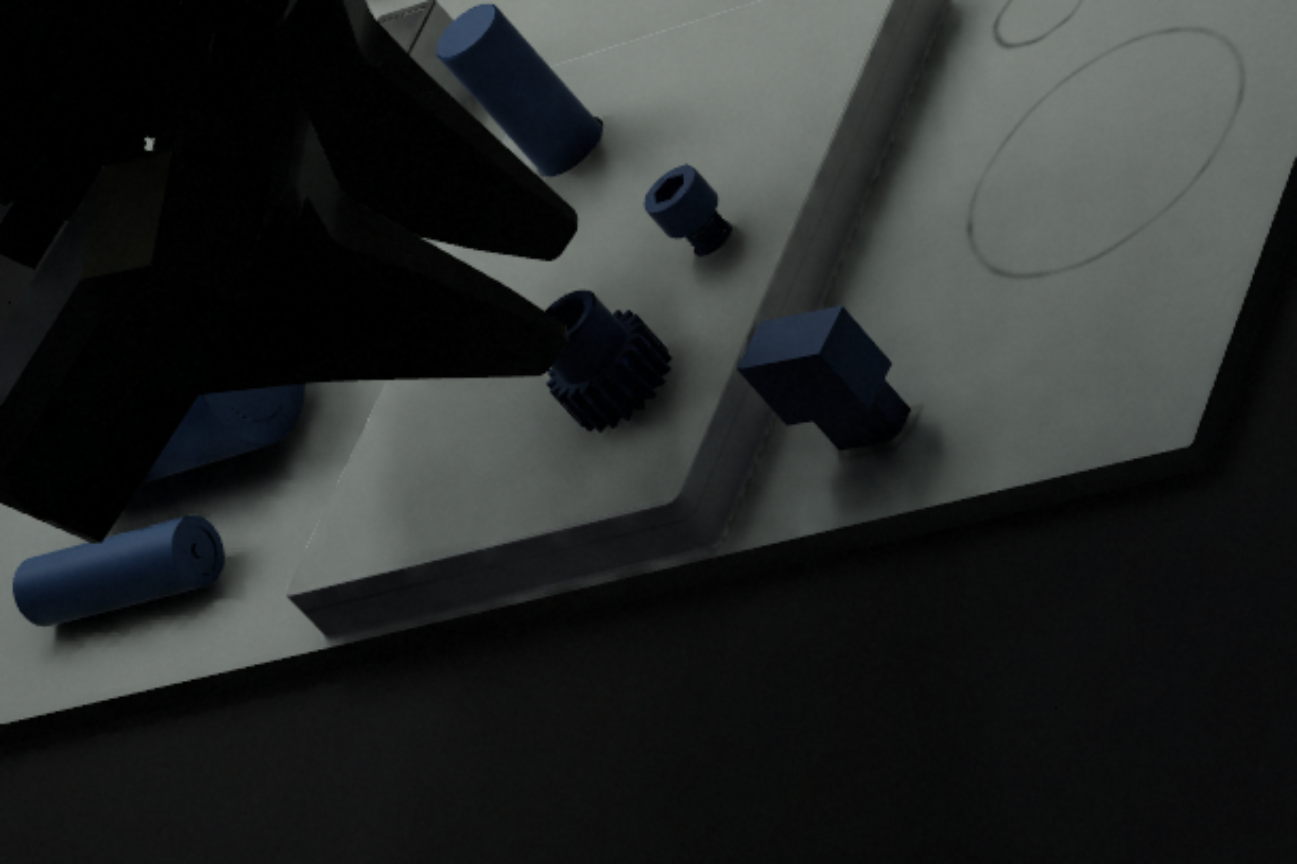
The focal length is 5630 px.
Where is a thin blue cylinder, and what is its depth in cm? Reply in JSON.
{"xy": [107, 567], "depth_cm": 117.0}
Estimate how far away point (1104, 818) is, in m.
0.94
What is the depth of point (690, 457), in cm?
105.7
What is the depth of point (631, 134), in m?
1.16
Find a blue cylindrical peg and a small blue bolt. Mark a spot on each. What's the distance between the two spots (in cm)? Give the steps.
Blue cylindrical peg: at (519, 66), depth ≈ 115.4 cm
Small blue bolt: at (678, 189), depth ≈ 110.7 cm
Difference across the image ≈ 4.3 cm
Depth difference = 115.4 − 110.7 = 4.7 cm
Straight-line distance = √(difference across the image² + depth difference²) = √(4.3² + 4.7²) = 6.4 cm
